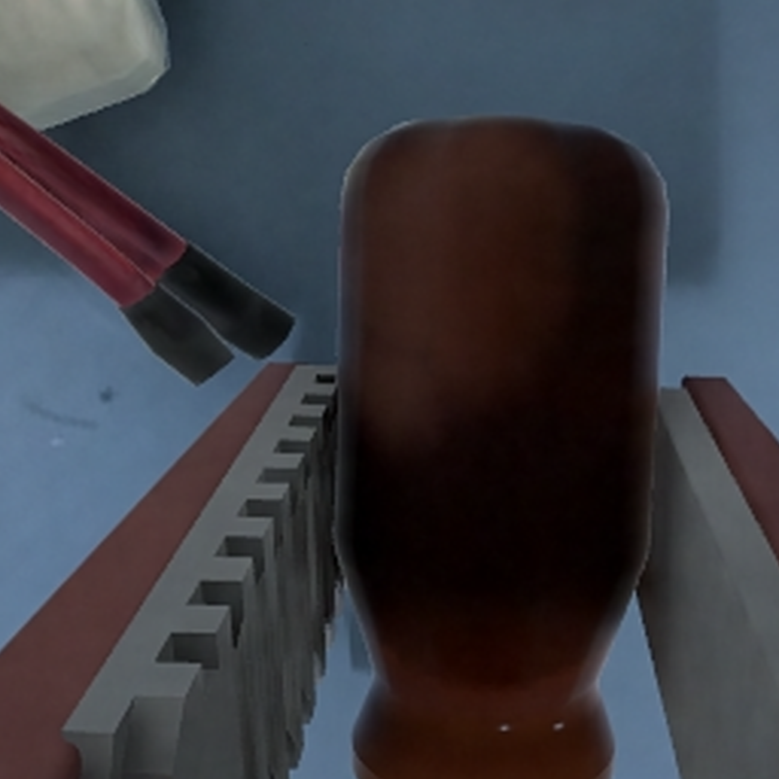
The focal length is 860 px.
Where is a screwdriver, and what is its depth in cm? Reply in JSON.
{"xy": [482, 214], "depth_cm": 5.7}
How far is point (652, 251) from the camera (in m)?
0.06
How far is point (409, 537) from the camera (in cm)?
6.1
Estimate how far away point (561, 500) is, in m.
0.06
